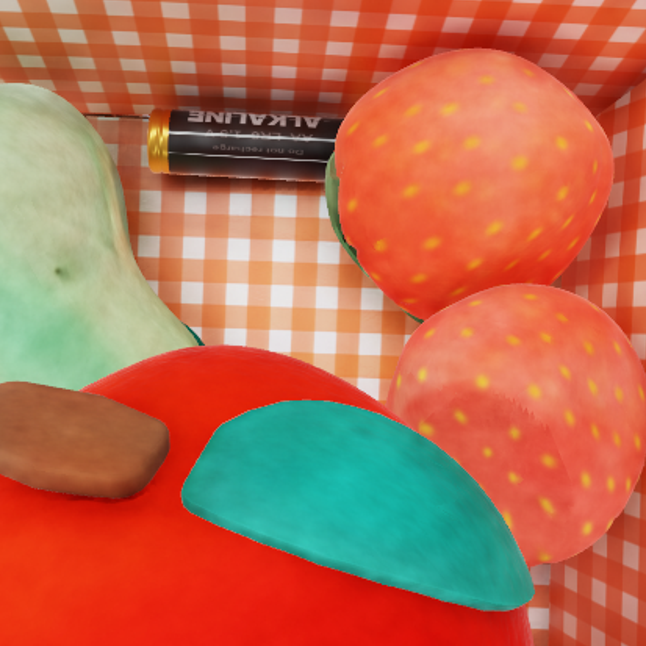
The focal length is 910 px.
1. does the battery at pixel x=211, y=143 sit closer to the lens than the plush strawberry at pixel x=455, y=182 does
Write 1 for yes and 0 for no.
0
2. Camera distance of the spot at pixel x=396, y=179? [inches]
6.7 inches
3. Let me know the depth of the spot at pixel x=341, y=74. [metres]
0.194 metres
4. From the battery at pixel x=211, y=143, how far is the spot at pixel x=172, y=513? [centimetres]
12.5 centimetres
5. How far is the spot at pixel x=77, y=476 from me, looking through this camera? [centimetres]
9.0 centimetres
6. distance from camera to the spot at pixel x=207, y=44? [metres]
0.183 metres
